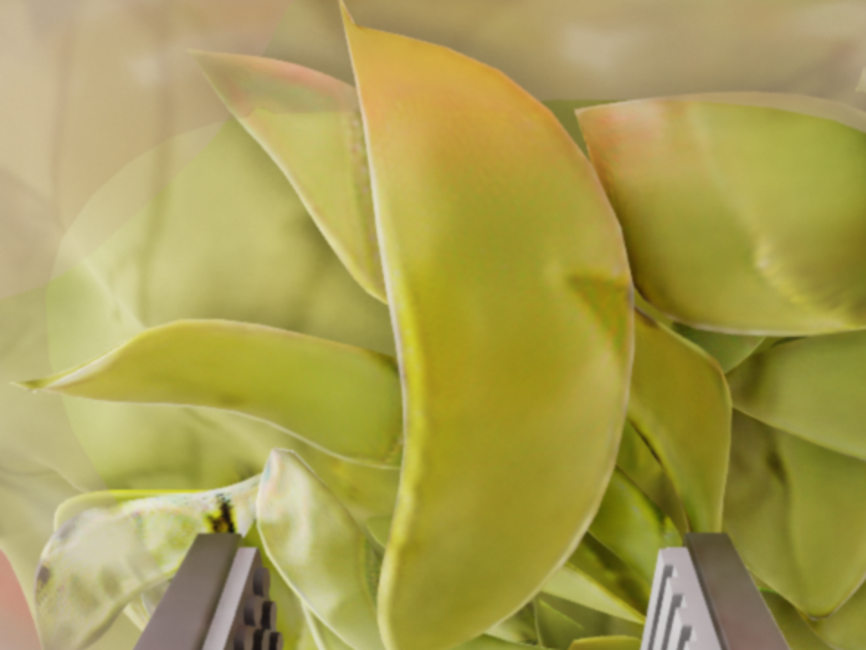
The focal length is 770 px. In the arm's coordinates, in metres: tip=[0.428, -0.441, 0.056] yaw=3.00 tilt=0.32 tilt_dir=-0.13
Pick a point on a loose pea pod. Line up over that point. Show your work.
Loose pea pod: at (505, 287)
Spot straight below the gripper: (500, 532)
Offset right in the picture ≈ -0.002 m
Offset up in the picture ≈ 0.032 m
Picture right, in the arm's axes = (cos(yaw), sin(yaw)) = (cos(3.00), sin(3.00)) = (-0.990, 0.141)
Picture up, in the arm's axes = (-sin(yaw), cos(yaw)) = (-0.141, -0.990)
Move = offset right * picture right + offset up * picture up = -0.002 * (-0.990, 0.141) + 0.032 * (-0.141, -0.990) = (-0.003, -0.032) m
New position = tip + move = (0.428, -0.441) + (-0.003, -0.032) = (0.425, -0.473) m
Length of the move = sqrt((-0.003)^2 + (-0.032)^2) = 0.032 m
Lined up before moving (within 0.02 m)? 0.032 >= 0.02, so no
